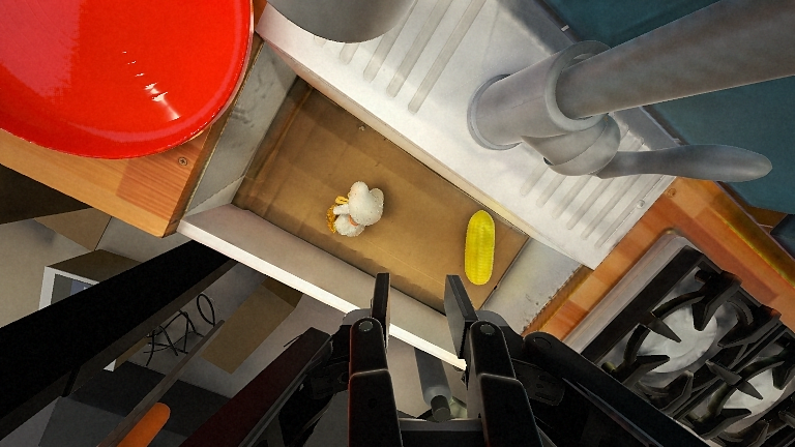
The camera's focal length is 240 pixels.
<question>how far is the white doll off the gripper line vertically in the hand cam
I need it in cm.</question>
<answer>up by 1.1 cm</answer>
<question>how far ahead of the gripper tips is the white doll along its axis
I need it in cm.</question>
<answer>10.8 cm</answer>
<question>Would the gripper have to move left or right to meet the white doll?</question>
<answer>left</answer>
<question>Is the separation between the yellow corn and the tool tip below 7 cm? Reply YES or NO.</question>
<answer>NO</answer>
